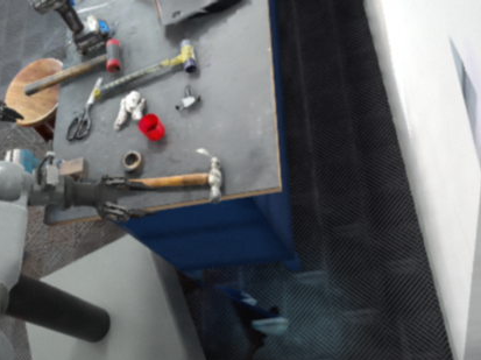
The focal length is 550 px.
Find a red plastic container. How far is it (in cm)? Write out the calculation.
Pixel: (150, 119)
Endpoints: (143, 115), (160, 138)
Apparent span = sqrt((160 - 143)^2 + (138 - 115)^2) = 29 px
Actual span: about 7.2 cm
Distance = focal length * actual span / apparent span = 550 * 7.2 / 29 = 136.6 cm
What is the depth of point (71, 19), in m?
1.50
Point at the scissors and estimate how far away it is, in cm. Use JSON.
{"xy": [82, 117], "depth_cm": 149.6}
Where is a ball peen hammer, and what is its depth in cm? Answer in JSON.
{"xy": [174, 180], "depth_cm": 129.0}
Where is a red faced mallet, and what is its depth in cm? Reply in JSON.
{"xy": [66, 75], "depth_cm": 156.5}
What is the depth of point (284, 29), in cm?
247.7
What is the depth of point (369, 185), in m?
2.05
